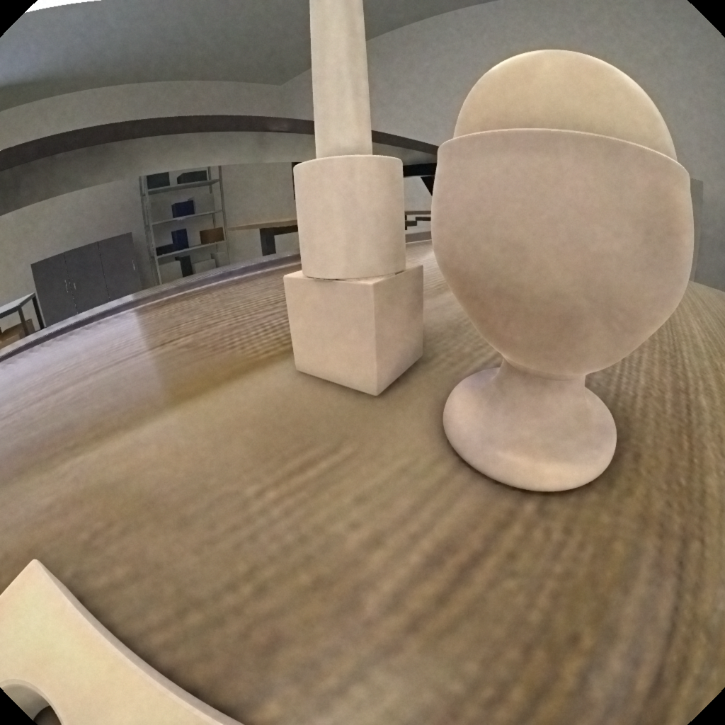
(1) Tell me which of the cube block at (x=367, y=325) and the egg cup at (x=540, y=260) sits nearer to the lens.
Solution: The egg cup
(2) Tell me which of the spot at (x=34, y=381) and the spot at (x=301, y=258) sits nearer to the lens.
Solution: The spot at (x=301, y=258)
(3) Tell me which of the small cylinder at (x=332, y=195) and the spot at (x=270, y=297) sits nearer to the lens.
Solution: The small cylinder at (x=332, y=195)
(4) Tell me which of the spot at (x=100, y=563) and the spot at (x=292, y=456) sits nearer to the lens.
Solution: The spot at (x=100, y=563)
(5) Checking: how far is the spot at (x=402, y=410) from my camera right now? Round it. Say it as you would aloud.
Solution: Three inches
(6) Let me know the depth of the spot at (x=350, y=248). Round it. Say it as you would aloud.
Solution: Three inches
